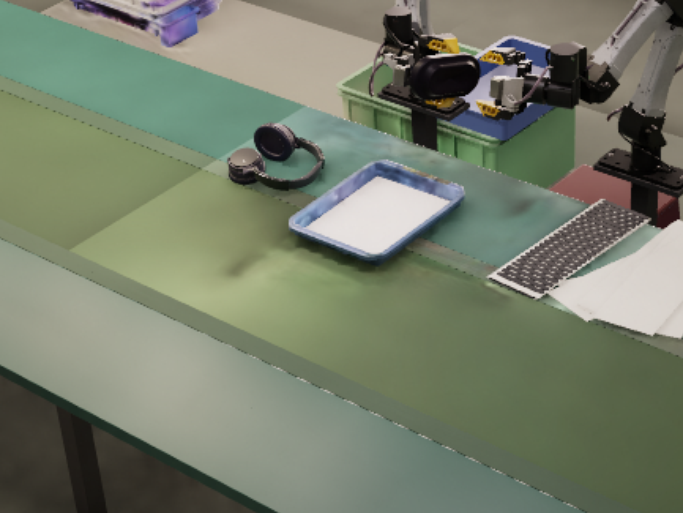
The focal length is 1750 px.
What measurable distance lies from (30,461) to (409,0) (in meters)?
1.46

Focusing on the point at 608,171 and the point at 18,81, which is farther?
the point at 18,81

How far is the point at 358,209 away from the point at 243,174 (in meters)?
0.28

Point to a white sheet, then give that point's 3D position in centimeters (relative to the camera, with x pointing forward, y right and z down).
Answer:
(674,265), at (342.1, 64.8, 1.8)

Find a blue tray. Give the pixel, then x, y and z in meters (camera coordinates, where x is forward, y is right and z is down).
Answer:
(314,212), at (3.661, -0.056, -0.092)

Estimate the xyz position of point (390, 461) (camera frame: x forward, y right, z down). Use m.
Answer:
(2.994, 0.084, 0.351)

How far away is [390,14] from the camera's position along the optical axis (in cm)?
366.1

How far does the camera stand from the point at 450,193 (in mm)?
3686

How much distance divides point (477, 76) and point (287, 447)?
37.95 inches

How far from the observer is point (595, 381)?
314.6 cm

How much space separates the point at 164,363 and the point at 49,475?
104.7cm

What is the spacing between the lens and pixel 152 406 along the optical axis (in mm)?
3168

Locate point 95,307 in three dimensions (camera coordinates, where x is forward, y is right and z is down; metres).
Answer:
(3.449, -0.485, 0.099)

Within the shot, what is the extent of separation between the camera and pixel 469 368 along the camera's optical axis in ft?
10.51

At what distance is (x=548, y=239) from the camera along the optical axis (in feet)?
11.59

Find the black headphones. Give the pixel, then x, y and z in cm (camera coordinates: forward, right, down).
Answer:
[276, 144], at (387.1, -14.3, -24.7)

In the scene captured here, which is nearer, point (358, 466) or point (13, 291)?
point (358, 466)

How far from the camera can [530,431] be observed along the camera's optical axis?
303.8 cm

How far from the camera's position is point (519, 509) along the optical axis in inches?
113.05

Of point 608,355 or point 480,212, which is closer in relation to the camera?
point 608,355
